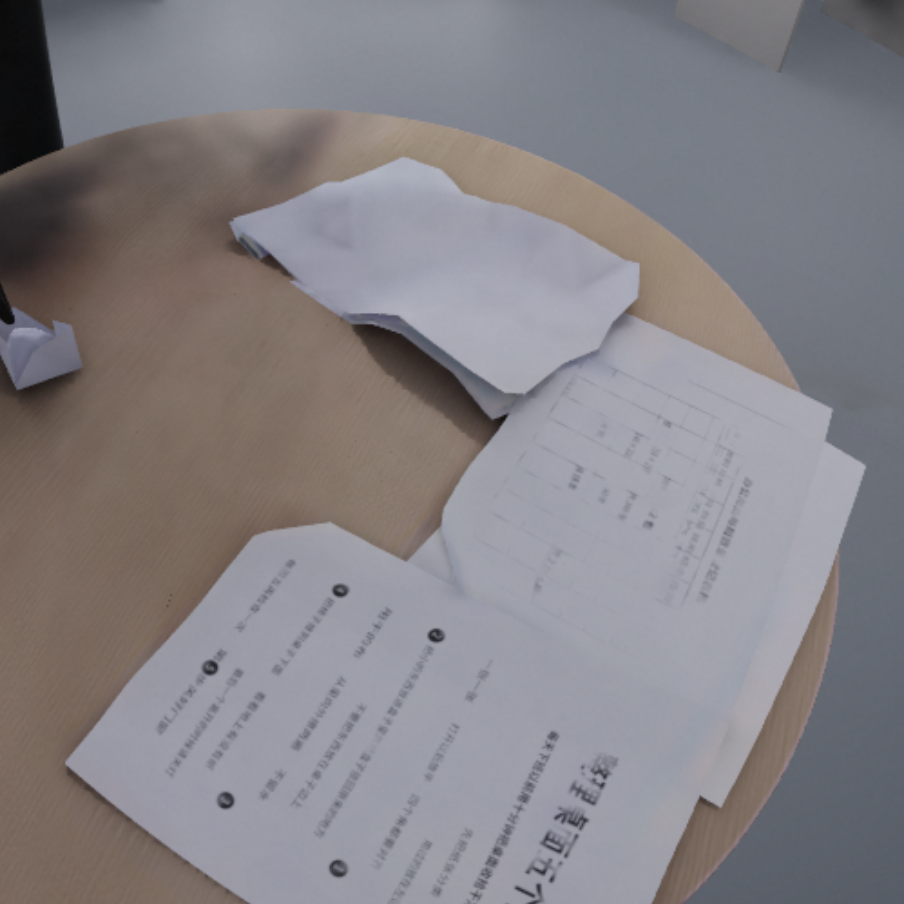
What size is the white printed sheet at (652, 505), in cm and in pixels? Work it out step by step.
Physical size ≈ 20.7 cm
Opposite edges: (496, 432), (784, 567)
Size in the image = √((784 - 496)² + (567 - 432)²) = 318 px
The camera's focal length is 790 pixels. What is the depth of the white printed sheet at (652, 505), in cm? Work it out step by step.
Distance = focal length × physical size / size in the image = 790 × 20.7 / 318 = 51.4 cm
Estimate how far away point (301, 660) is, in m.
0.395
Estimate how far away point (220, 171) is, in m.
0.696
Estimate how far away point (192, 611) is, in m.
0.403
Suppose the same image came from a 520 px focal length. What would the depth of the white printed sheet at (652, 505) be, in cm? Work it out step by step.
Distance = focal length × physical size / size in the image = 520 × 20.7 / 318 = 33.8 cm
